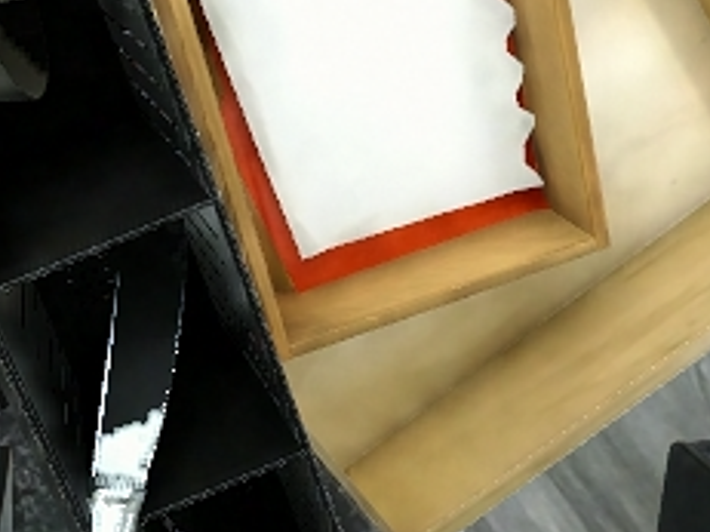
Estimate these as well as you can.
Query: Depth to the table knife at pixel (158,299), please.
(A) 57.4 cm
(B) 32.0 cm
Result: (B) 32.0 cm
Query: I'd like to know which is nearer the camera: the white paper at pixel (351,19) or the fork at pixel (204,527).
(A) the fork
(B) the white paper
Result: (A) the fork
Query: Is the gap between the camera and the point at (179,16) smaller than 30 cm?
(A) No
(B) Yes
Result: (A) No
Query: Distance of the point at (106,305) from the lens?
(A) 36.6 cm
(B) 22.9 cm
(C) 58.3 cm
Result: (A) 36.6 cm
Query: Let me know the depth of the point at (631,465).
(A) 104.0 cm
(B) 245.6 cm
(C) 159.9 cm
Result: (C) 159.9 cm
